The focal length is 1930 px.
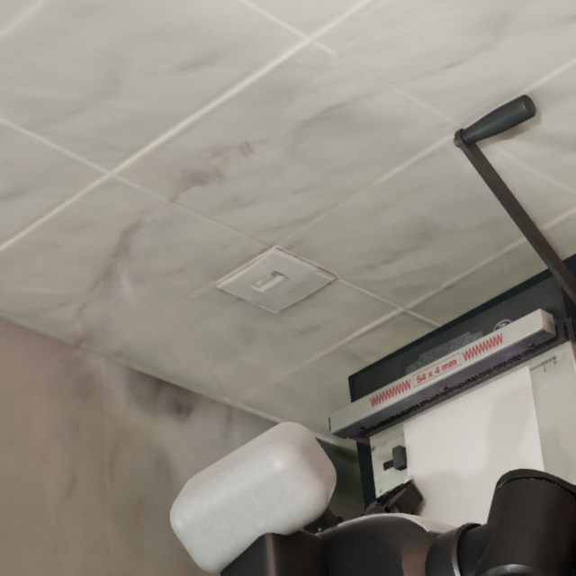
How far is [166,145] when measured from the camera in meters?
2.322

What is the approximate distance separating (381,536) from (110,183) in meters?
0.708

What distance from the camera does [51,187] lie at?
237.7 centimetres

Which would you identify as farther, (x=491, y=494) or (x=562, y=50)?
(x=491, y=494)

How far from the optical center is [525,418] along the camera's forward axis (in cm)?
244.9

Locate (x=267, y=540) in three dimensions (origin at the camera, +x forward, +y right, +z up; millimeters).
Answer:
(1849, -19, -242)

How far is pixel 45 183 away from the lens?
93.19 inches

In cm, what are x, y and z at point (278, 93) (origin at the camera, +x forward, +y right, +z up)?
(225.4, -1.1, 22.7)

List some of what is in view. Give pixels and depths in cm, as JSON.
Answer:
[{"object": "white wall switch", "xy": [274, 265], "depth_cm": 256.3}]

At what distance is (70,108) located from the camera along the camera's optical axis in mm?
2242

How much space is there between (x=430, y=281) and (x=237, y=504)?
2.842 feet

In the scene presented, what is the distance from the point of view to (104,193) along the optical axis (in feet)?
7.870

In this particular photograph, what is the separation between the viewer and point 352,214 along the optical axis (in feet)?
8.170

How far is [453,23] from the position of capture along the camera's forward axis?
217.3 cm

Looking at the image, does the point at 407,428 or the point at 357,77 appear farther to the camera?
the point at 407,428

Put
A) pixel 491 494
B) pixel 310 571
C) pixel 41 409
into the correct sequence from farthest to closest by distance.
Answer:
pixel 41 409 > pixel 491 494 > pixel 310 571

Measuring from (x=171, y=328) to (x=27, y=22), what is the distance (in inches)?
27.50

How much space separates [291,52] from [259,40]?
0.143 ft
